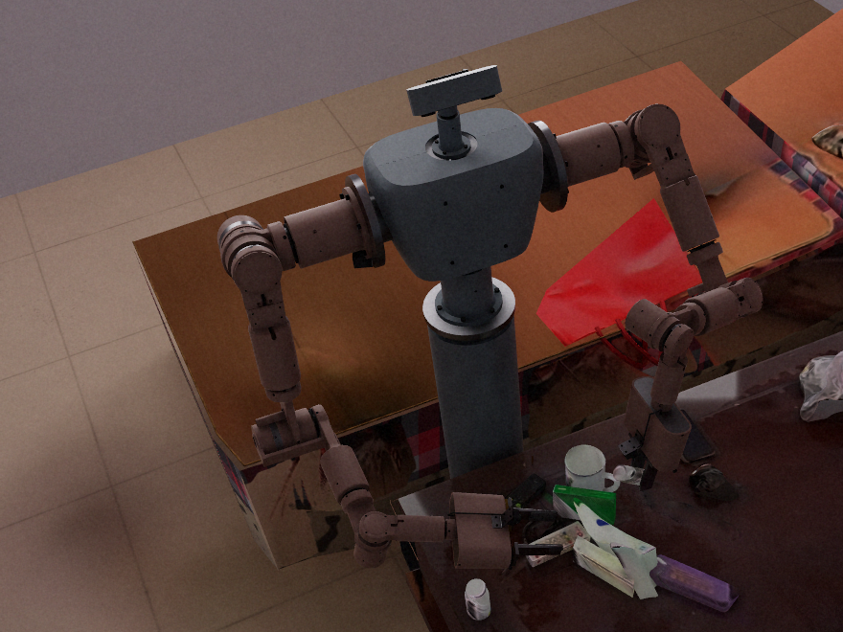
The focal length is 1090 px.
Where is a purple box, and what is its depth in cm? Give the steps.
Pixel: (672, 581)
Edges: (654, 567), (734, 601)
Apparent span = √((734 − 654)² + (601 − 567)²) = 87 px
Physical span ≈ 16.2 cm
Depth = focal length × physical span / apparent span = 1090 × 16.2 / 87 = 203.0 cm
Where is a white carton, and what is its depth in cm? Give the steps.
Pixel: (599, 565)
Edges: (573, 546), (633, 583)
Apparent span = √((633 − 573)² + (583 − 546)²) = 70 px
Physical span ≈ 14.0 cm
Depth = focal length × physical span / apparent span = 1090 × 14.0 / 70 = 218.0 cm
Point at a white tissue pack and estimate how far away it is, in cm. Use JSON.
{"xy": [633, 561], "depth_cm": 206.4}
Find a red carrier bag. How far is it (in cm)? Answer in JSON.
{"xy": [647, 251], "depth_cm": 291.0}
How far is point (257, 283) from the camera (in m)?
1.860
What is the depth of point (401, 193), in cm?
184.0
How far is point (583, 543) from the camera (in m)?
2.136
